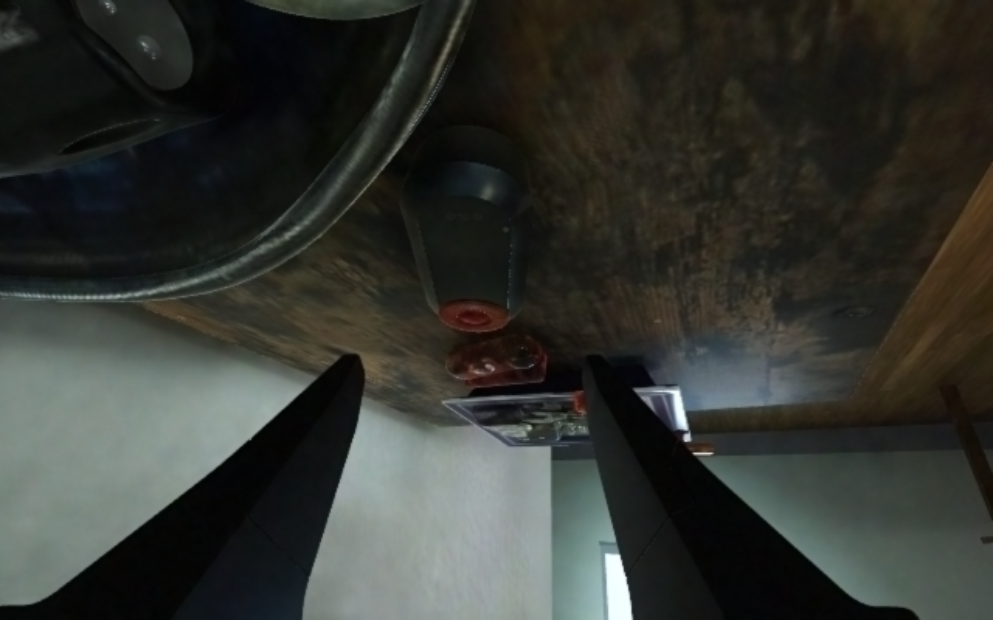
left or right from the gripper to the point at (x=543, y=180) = Right
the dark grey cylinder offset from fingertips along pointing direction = 2.8 centimetres
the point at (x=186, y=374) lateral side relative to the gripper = Left
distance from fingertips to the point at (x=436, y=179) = 5.0 centimetres
